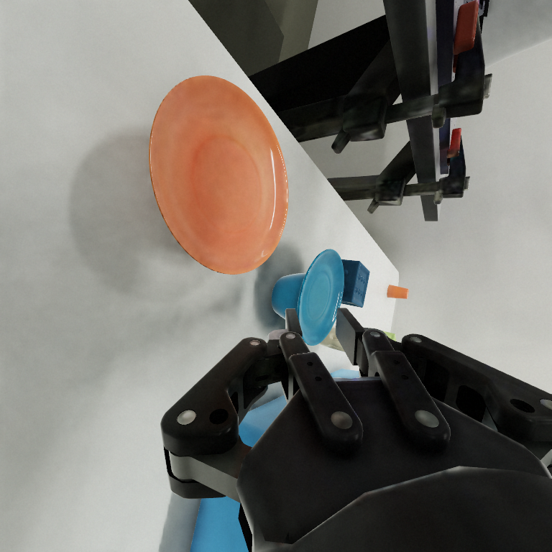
From where the picture was taken, the orange plate seen at (218,152) is about 12.7 centimeters away.
From the viewpoint of this photo, the blue plate seen at (317,302) is 24.8 centimeters away.
Relative to the camera, point (479,367) sits at a depth of 9.9 centimeters.
Point (294,328) appears at a camera distance of 13.8 centimeters.
Looking at point (34,162) and point (117,148), the camera sits closer to point (34,162).
Relative to the camera, point (116,498) sits at a depth of 15.1 centimeters.
Between point (463,276) and point (71,78), the greater distance from the camera belongs to point (463,276).
The distance of the blue plate seen at (317,302) from point (71,78) is about 22.6 centimeters.
